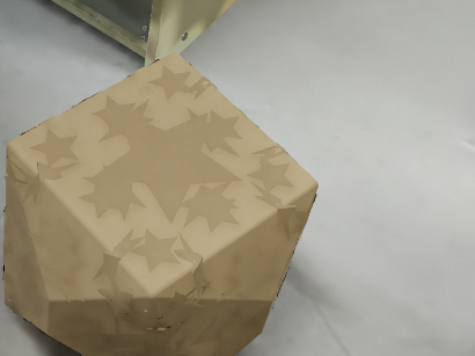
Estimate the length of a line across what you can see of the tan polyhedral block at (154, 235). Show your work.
Physical size: about 24.6 cm
Edges: (34, 126), (261, 332)
Apparent size = sqrt((261 - 34)^2 + (332 - 126)^2) = 307 px
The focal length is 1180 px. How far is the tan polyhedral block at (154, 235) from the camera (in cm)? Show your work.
Depth = focal length * physical size / apparent size = 1180 * 24.6 / 307 = 94.6 cm
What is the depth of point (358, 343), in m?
1.063
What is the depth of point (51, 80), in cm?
120.6
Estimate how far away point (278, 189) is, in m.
0.932
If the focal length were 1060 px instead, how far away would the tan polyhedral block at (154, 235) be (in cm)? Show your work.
Depth = focal length * physical size / apparent size = 1060 * 24.6 / 307 = 84.9 cm
